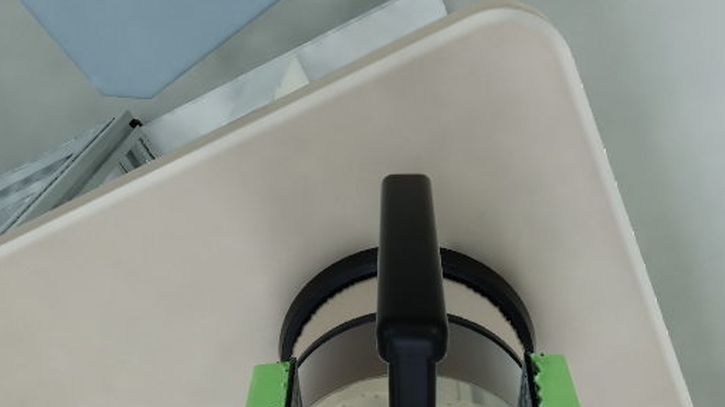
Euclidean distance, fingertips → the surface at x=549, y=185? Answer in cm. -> About 14.7 cm.
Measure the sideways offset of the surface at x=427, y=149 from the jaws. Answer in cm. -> Right 1.0 cm.
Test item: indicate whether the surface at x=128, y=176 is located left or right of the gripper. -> Left.
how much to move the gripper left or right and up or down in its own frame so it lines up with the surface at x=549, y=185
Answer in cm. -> Right 5.5 cm, then down 1.1 cm.
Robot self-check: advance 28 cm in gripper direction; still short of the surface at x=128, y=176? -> No.
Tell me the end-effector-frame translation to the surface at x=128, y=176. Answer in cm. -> Left 10.2 cm, then down 1.4 cm, then forward 14.7 cm.
